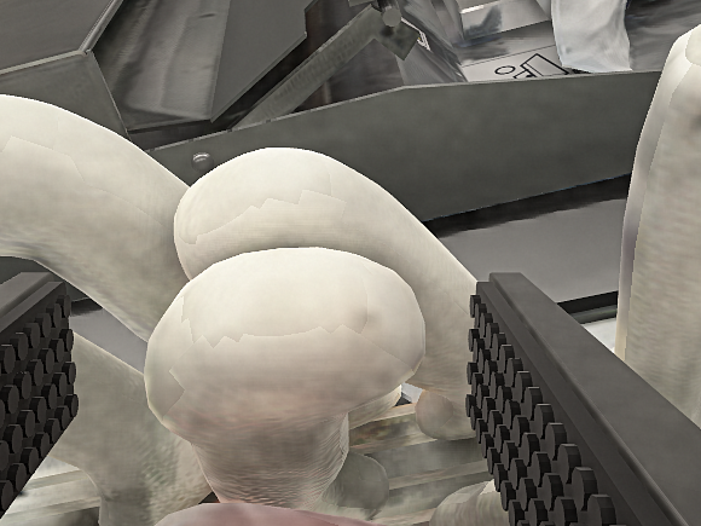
by how far is the point at (681, 53) above or below the gripper axis in the wrist cam image
1: 1.6 inches down
2: 1.6 inches up
2
Moving forward 0.4 inches along where it's aimed, does the hand stay short of the point at (688, 250)?
1: Yes
2: No
1
How far do the fingertips need to slide left or right to match up with the point at (681, 53)?
1: 2.3 inches to the left
2: 2.3 inches to the right
2
Which way and how far, horizontally and vertically, to line the fingers up with the point at (688, 250)?
1: 2.7 inches to the left, 0.3 inches up
2: 2.7 inches to the right, 0.3 inches up
2
